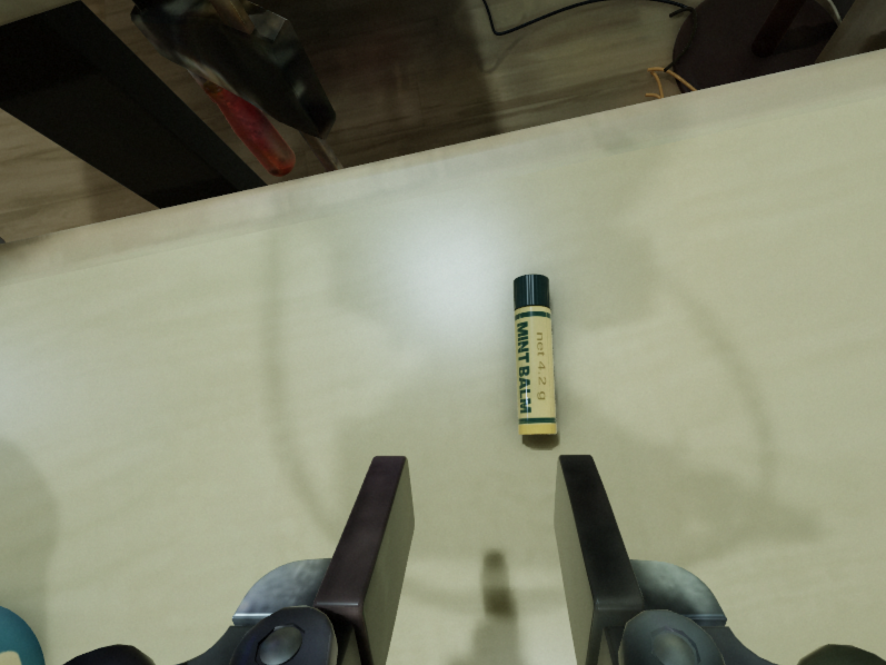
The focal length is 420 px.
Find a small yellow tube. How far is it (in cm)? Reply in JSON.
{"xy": [537, 329], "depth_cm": 17.5}
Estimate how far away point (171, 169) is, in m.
0.433
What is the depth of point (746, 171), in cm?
19.4
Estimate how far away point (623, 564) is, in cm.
6.5
